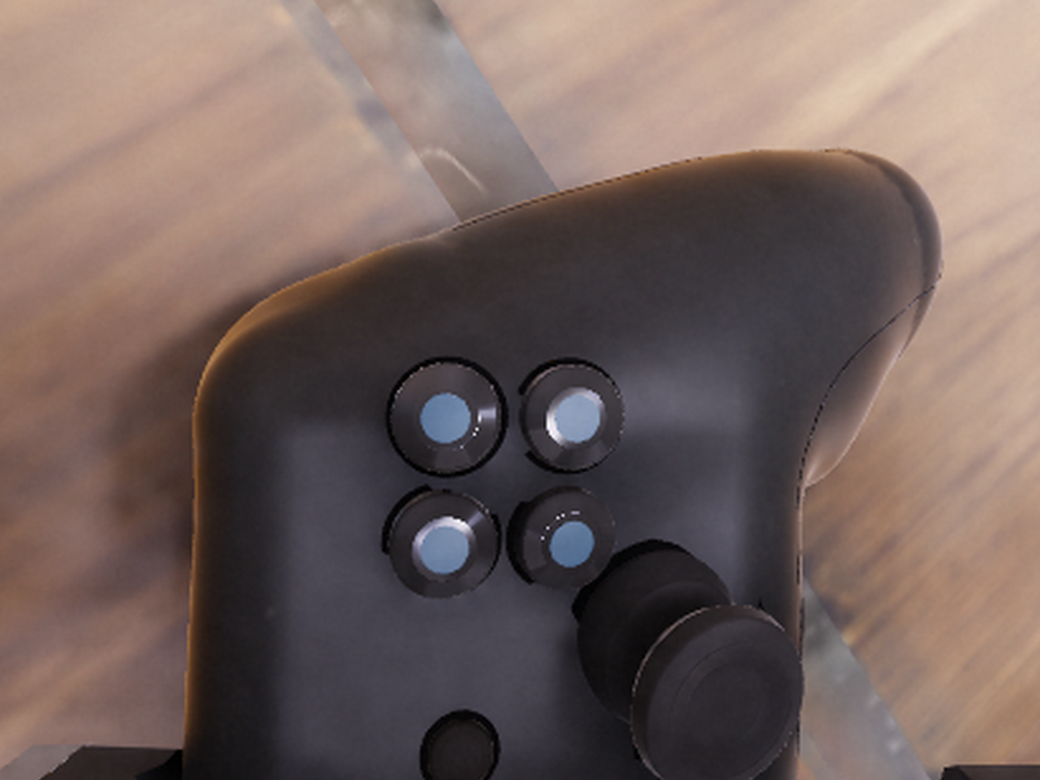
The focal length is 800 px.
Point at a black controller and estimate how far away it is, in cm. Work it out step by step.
Location: (512, 467)
Opposite edges: (192, 548), (801, 559)
Size in pixels = √((801 - 192)² + (559 - 548)²) = 609 px
Actual size ≈ 6.1 cm
Distance = focal length · actual size / size in pixels = 800 · 6.1 / 609 = 8.0 cm
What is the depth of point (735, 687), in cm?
7.3
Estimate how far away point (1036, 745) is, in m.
0.16
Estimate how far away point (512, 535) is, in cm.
7.8
